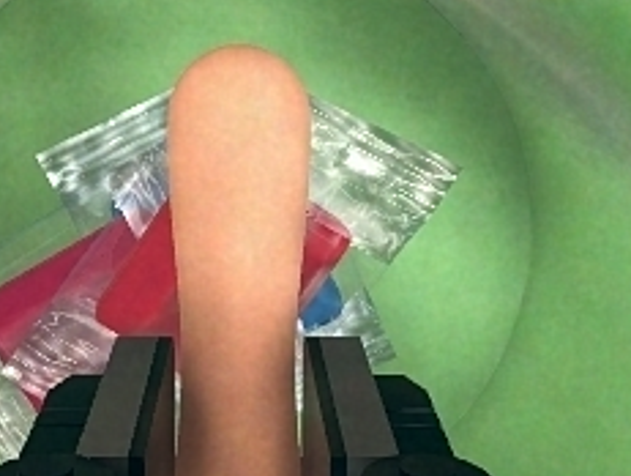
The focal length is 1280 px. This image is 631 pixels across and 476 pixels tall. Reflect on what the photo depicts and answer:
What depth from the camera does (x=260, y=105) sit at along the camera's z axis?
14.0 centimetres

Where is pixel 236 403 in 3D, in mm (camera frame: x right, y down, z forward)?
(-9, 19, 150)

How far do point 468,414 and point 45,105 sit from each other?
0.099 meters

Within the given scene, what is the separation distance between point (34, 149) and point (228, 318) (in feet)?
0.318

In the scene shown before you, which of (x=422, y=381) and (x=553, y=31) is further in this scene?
(x=422, y=381)

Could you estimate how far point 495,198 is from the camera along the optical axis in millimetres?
240

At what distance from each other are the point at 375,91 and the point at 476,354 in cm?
5.5

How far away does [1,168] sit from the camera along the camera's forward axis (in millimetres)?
232

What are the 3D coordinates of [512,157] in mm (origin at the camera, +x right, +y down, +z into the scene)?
(36, -15, 238)

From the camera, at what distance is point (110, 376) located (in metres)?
0.140

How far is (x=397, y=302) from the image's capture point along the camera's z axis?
244 mm

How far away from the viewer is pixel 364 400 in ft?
0.444

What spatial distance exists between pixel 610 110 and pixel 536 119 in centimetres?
5.7

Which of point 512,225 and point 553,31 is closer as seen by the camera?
point 553,31

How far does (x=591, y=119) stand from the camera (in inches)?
7.09

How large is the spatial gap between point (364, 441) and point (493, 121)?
0.398ft

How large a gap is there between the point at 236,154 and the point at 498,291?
0.374ft

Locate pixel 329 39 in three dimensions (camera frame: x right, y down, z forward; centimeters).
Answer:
(0.2, -3.6, 23.0)

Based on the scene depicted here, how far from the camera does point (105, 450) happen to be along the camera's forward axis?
122mm

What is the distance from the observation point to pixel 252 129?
5.54 inches
